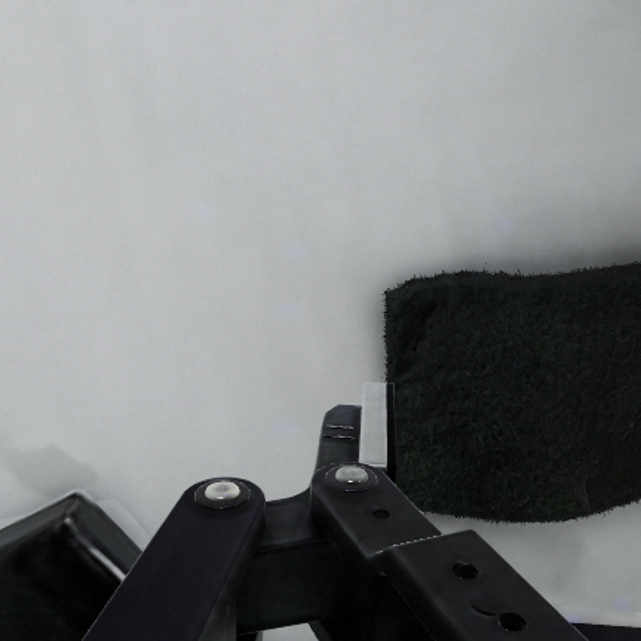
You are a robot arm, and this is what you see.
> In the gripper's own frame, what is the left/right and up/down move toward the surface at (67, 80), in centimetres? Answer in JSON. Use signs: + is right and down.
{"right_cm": -14.5, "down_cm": -6.5}
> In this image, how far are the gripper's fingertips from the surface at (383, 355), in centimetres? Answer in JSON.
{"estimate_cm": 17.4}
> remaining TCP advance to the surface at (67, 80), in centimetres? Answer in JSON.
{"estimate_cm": 13.6}
